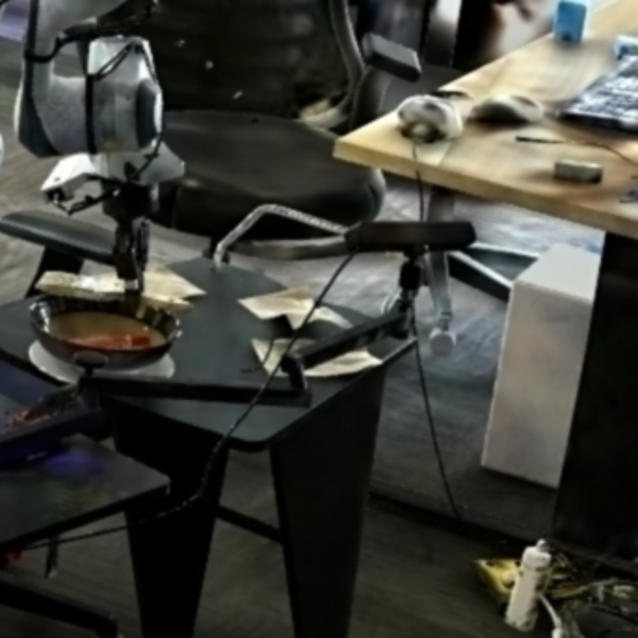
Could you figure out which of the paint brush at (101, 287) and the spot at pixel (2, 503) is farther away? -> the paint brush at (101, 287)
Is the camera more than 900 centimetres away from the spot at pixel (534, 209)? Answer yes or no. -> no
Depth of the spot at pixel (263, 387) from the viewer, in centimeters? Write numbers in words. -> three hundred thirty-six centimetres
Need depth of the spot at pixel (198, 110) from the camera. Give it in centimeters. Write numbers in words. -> five hundred eighty centimetres
